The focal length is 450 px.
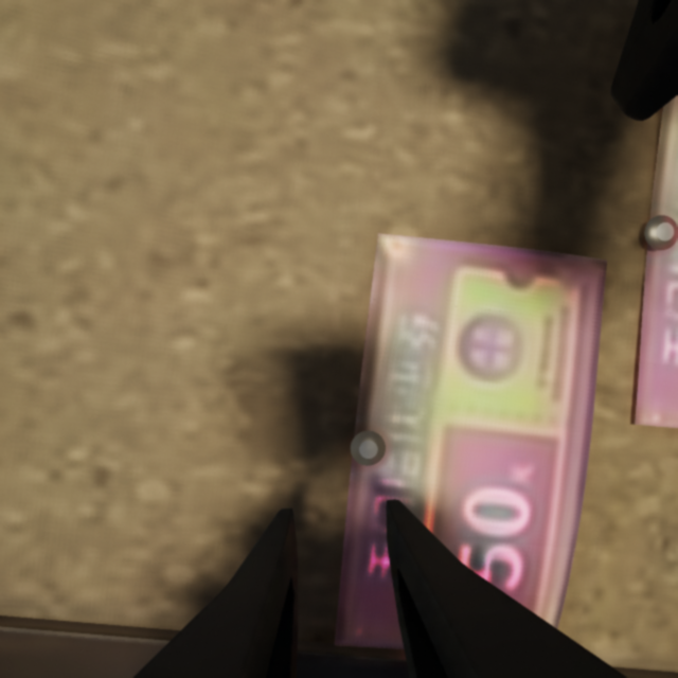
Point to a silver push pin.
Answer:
(371, 448)

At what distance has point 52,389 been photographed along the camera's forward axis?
0.136 m

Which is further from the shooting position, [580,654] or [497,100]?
[497,100]

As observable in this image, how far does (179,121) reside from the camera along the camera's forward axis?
0.444ft

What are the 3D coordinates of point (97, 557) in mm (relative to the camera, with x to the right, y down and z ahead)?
(-74, 67, 138)

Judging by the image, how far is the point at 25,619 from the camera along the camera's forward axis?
13.7 centimetres

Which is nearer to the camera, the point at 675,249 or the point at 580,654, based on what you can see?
the point at 580,654

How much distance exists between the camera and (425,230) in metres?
0.139

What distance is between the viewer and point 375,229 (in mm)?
139

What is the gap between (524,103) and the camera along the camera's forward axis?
13.9cm

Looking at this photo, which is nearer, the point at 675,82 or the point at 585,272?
the point at 675,82

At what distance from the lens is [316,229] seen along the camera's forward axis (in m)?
0.138

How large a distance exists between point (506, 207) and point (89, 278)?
129mm

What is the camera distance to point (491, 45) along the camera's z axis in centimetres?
13.8

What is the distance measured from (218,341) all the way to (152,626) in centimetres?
9.1

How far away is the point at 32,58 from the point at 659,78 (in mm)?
162

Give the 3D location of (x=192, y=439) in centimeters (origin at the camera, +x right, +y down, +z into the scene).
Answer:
(-4.5, 3.1, 13.8)

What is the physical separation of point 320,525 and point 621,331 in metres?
0.113
